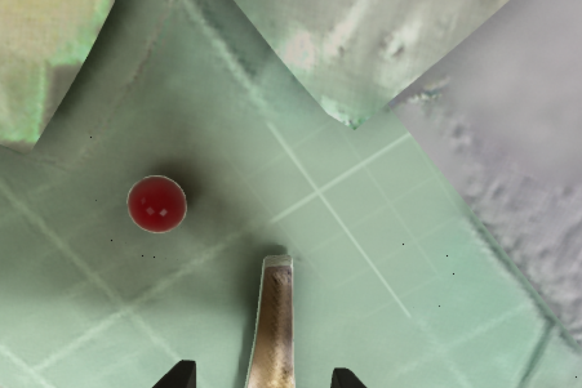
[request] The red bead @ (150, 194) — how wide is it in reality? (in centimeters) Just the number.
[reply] 1.1
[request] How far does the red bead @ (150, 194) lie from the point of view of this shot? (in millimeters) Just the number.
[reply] 106
